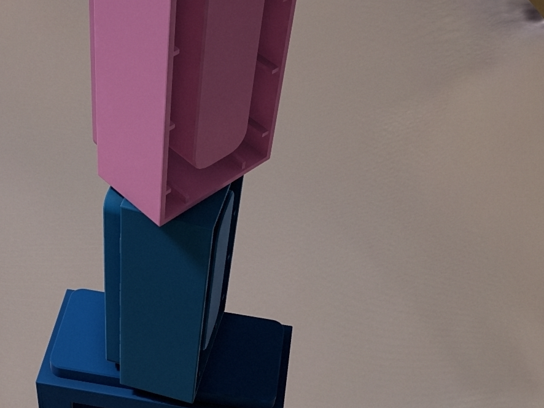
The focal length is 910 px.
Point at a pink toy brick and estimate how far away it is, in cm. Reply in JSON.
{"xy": [153, 102], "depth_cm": 15.7}
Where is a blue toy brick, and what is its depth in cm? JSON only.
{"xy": [184, 279], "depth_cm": 19.2}
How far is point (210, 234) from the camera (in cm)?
18.0
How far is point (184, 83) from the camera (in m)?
0.163
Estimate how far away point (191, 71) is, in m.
0.159
